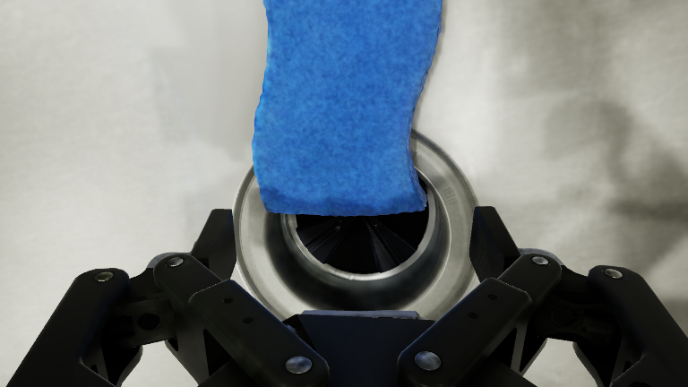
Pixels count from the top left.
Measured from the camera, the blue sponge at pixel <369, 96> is 0.20 metres away.
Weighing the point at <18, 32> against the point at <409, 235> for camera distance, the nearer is the point at <18, 32>.
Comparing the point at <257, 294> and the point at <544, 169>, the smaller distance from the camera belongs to the point at <544, 169>.
